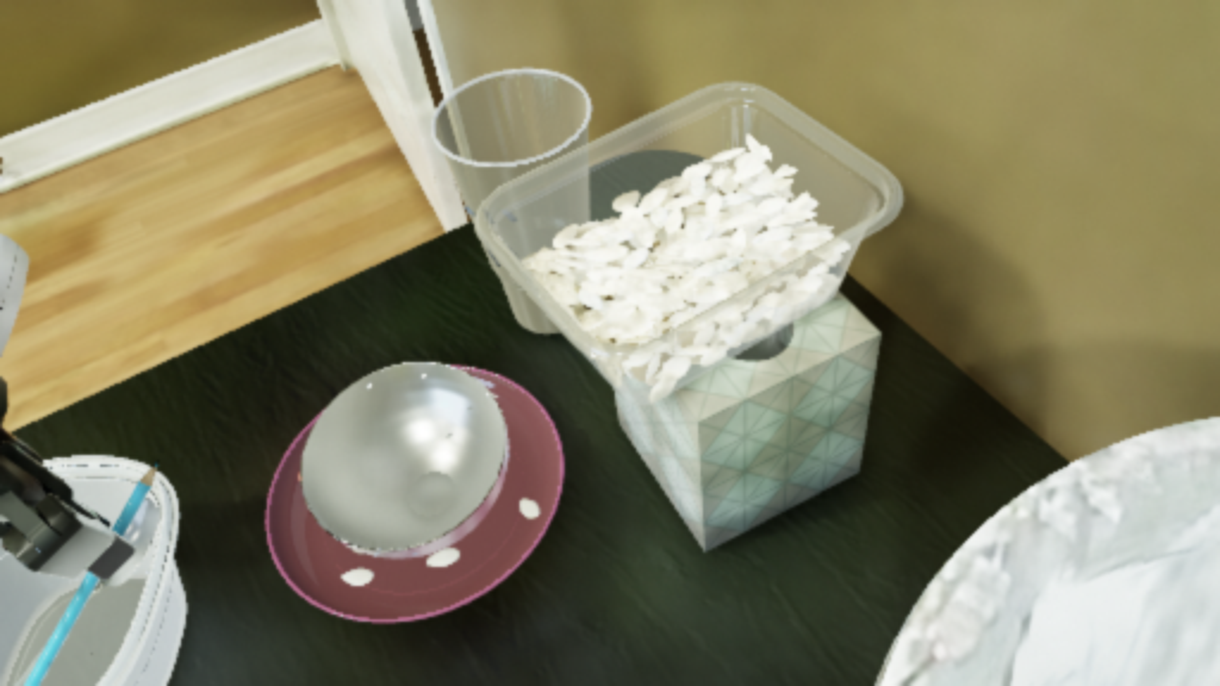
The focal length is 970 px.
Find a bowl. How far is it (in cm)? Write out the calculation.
Location: (444, 427)
Edges: (303, 459), (507, 459)
Apparent span = 507 - 303 = 204 px
Real span ~ 12.1 cm
Depth = focal length * real span / apparent span = 970 * 12.1 / 204 = 57.5 cm
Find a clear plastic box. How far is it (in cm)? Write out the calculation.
Location: (656, 139)
Edges: (636, 120), (764, 338)
Apparent span = sqrt((764 - 636)**2 + (338 - 120)**2) = 253 px
Real span ~ 13.8 cm
Depth = focal length * real span / apparent span = 970 * 13.8 / 253 = 52.9 cm
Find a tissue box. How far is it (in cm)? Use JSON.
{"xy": [775, 408], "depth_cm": 50.3}
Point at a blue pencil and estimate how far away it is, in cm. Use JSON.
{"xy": [65, 627], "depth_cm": 53.4}
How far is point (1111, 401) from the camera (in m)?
0.546
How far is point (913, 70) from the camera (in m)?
0.566
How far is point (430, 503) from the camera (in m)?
0.607
